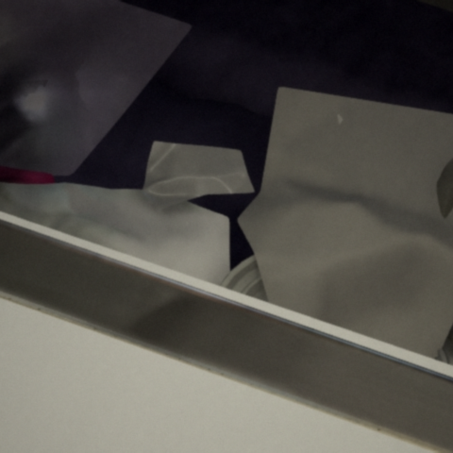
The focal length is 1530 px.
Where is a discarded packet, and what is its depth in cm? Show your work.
Pixel: (185, 166)
Endpoints: (145, 177), (243, 159)
Apparent size = √((243 - 145)² + (177 - 159)²) = 100 px
True size ≈ 3.9 cm
Distance = focal length × true size / apparent size = 1530 × 3.9 / 100 = 59.7 cm
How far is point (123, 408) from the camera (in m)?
0.351
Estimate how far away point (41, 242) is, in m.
0.367
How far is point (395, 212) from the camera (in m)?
0.567
